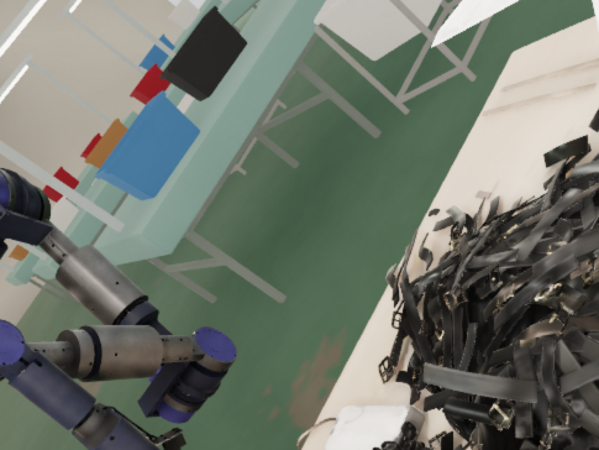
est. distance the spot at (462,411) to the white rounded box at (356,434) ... 28 cm
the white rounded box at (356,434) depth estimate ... 86 cm
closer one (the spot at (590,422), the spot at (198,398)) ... the spot at (590,422)
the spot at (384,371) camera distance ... 93 cm
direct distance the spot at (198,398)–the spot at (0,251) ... 37 cm
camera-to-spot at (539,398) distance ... 55 cm
